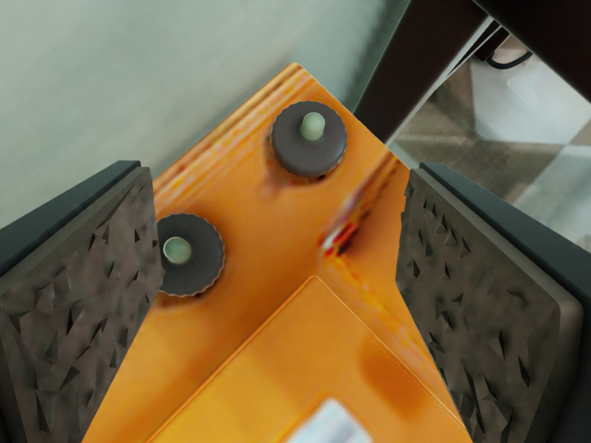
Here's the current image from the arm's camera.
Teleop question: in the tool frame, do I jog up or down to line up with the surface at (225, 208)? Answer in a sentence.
To aim directly at the surface at (225, 208), the end effector must shift, in its own frame, down.
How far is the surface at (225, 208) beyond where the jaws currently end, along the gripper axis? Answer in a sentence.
Measured along the approach axis, the fingertips are short of the surface at (225, 208) by 10.1 cm.
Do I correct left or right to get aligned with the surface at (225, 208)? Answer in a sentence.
The lateral correction needed for the surface at (225, 208) is to the left.
